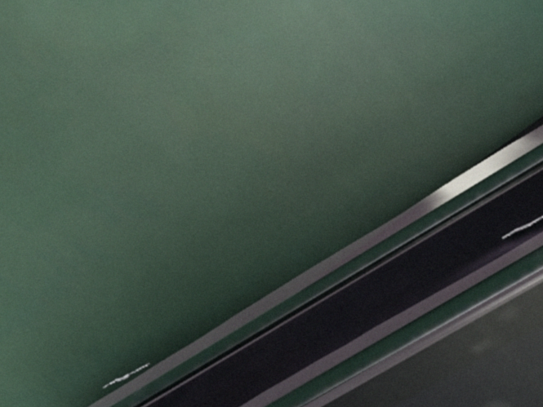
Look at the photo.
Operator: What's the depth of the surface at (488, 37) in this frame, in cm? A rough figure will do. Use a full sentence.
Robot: From the lens, the surface at (488, 37) is about 18cm away.
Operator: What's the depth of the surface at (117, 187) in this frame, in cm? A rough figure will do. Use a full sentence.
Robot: The surface at (117, 187) appears at a camera distance of 19cm.
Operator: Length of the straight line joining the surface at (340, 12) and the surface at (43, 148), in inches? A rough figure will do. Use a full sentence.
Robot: The surface at (340, 12) and the surface at (43, 148) are 3in apart.
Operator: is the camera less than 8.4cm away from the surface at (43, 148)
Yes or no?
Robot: No
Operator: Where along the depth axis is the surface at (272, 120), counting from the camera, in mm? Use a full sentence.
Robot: Seen from the camera, the surface at (272, 120) lies at a depth of 187mm.
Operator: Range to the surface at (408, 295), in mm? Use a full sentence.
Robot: In camera coordinates, the surface at (408, 295) has a depth of 165mm.
